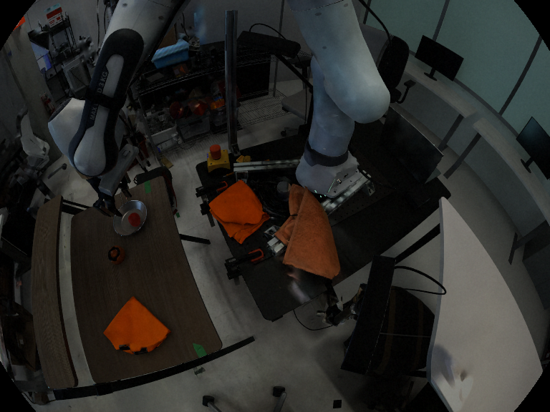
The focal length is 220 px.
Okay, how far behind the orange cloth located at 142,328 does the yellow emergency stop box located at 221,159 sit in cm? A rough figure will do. 28 cm
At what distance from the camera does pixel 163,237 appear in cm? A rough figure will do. 61 cm
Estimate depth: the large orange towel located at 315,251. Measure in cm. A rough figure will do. 54 cm
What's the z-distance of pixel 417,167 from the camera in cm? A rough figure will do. 79 cm
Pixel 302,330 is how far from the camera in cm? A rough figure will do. 107 cm
